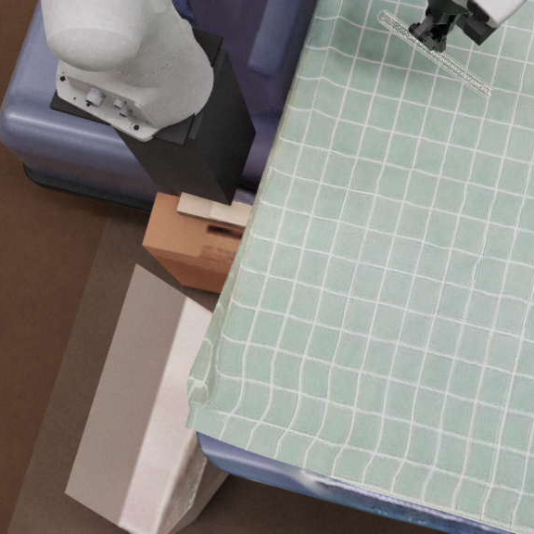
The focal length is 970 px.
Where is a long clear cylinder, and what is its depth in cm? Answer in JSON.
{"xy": [453, 69], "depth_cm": 133.1}
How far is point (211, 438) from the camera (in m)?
1.26
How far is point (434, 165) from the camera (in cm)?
132.3
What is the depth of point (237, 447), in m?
1.26
